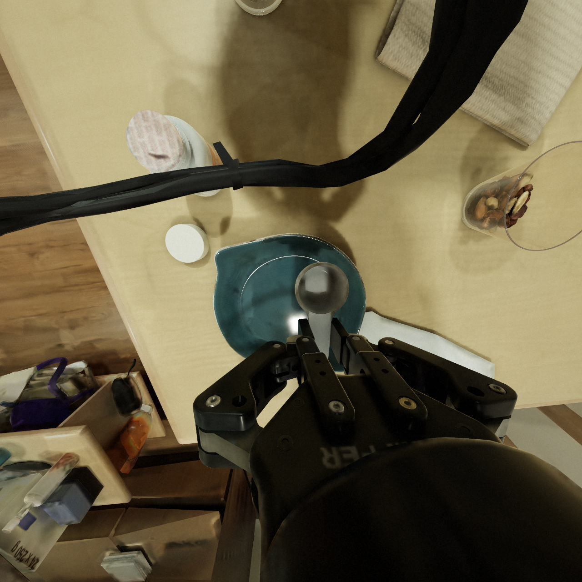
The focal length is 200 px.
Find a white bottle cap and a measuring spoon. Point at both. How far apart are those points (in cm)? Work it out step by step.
White bottle cap: pixel (185, 244), depth ≈ 22.9 cm
Measuring spoon: pixel (318, 286), depth ≈ 17.1 cm
Difference across the image ≈ 15.4 cm
Depth difference = 22.9 − 17.1 = 5.8 cm
Total distance = √(difference across the image² + depth difference²) = √(15.4² + 5.8²) = 16.5 cm
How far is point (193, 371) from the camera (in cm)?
31.0
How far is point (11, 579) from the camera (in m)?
0.74
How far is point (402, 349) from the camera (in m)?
0.11
